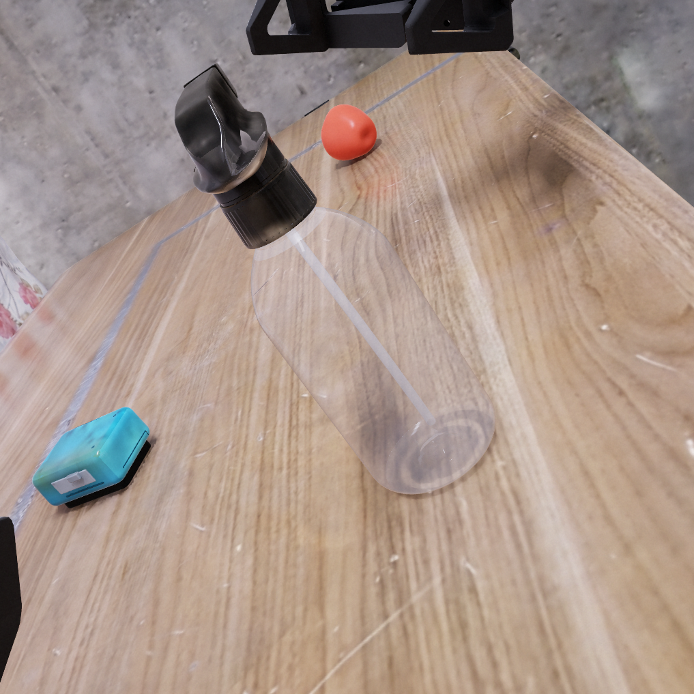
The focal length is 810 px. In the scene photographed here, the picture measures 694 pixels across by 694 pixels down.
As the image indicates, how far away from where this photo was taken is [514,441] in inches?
13.10

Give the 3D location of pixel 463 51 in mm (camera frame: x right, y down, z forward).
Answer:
(59, -148, 405)

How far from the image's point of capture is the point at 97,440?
0.503m

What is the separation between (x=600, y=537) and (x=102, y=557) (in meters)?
0.288

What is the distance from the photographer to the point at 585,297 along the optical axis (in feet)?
1.270

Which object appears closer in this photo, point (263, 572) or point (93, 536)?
point (263, 572)

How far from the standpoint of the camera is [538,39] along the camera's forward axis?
1.157 meters

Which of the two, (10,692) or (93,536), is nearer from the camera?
(10,692)

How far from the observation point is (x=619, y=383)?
0.325 meters

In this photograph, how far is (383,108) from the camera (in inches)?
37.05

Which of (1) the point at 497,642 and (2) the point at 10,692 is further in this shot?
(2) the point at 10,692

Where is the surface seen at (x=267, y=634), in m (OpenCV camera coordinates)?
(-0.032, 0.113, 0.324)

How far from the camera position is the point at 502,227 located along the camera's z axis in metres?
0.500

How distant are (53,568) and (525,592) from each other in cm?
31.2

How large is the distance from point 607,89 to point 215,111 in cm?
106.4

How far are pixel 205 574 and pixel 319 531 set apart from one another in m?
0.064

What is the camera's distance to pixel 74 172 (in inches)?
49.26
